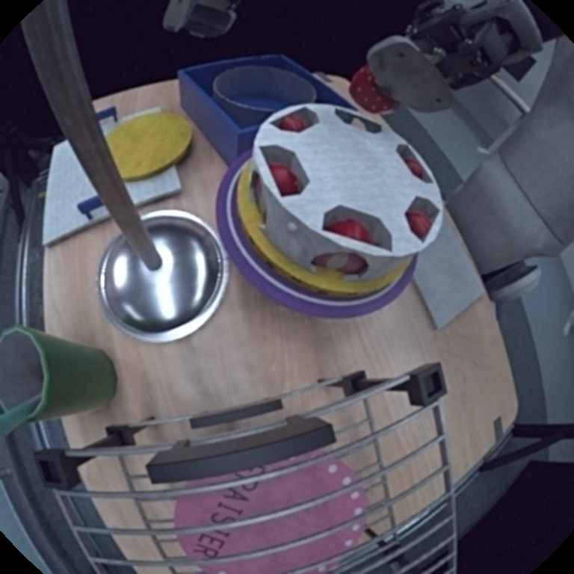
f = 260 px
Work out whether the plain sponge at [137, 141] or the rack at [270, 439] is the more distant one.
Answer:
The plain sponge.
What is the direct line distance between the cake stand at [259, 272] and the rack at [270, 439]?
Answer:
~12.7 centimeters.
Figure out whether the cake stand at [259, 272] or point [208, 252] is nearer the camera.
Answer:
The cake stand at [259, 272].
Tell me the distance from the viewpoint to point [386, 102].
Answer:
~14.6 centimeters.
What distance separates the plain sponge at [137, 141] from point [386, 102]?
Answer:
~30.7 centimeters.
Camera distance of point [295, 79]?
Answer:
~32.5 centimeters.
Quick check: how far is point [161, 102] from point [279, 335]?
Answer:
~43.1 centimeters.
